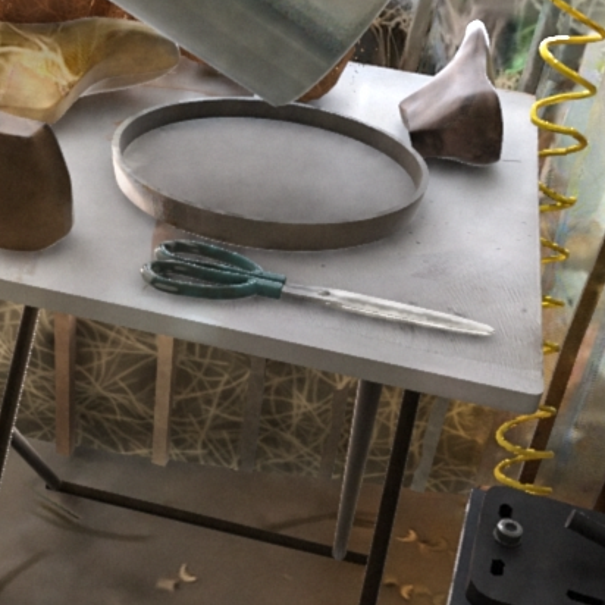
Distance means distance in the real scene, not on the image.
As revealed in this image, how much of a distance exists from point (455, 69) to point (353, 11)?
31.4 cm

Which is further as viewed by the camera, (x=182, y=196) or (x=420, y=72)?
(x=420, y=72)

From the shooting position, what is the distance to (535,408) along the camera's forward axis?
21.71 inches

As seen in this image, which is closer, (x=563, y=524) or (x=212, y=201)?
(x=563, y=524)

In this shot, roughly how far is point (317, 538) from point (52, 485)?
376mm

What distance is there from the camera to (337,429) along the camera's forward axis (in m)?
1.387

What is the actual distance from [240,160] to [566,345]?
666 millimetres

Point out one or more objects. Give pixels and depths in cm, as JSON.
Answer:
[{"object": "teal handled scissors", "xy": [256, 278], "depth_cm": 59.7}, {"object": "shallow round grey disc", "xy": [344, 171], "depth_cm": 76.3}]

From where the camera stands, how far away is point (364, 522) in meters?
1.371

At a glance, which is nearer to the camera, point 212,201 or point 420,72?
point 212,201

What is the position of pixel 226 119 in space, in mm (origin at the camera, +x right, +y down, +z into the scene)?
(-65, -158, 828)

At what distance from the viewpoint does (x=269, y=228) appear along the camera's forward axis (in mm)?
635

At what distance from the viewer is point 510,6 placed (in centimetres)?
110.9

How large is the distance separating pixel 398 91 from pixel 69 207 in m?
0.473

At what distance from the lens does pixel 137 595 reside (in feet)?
3.955

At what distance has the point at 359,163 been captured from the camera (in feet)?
2.557

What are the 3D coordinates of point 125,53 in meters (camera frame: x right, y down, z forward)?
(-0.150, -0.211, 0.812)

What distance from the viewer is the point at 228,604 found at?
1.212m
